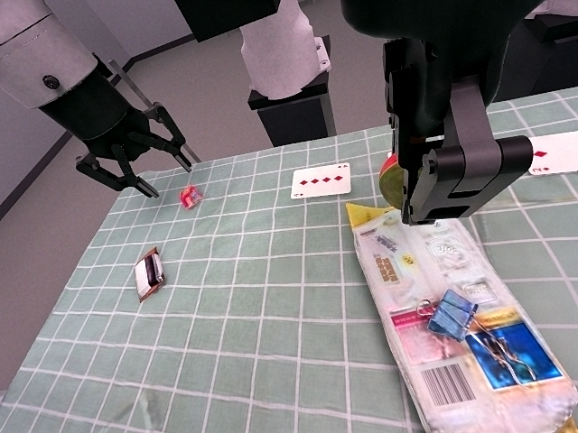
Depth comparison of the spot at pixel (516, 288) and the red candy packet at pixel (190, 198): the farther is the red candy packet at pixel (190, 198).
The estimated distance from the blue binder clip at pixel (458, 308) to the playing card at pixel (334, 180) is 22 cm.
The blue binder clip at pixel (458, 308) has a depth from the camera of 17 cm.
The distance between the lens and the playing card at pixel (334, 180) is 34 cm.
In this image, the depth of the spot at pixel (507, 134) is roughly 30 cm.
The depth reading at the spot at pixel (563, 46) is 35 cm.
